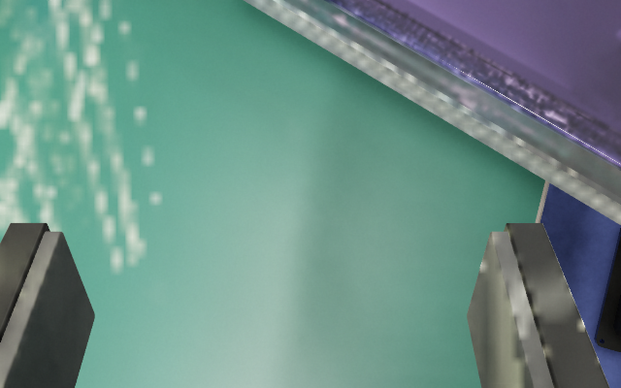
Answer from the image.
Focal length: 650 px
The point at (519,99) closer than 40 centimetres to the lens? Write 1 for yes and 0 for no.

1

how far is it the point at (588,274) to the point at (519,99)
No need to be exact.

80 centimetres

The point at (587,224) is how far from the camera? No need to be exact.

92 centimetres

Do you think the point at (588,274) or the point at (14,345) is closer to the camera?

The point at (14,345)

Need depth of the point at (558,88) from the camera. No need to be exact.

20 centimetres

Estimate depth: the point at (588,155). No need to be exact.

20 centimetres

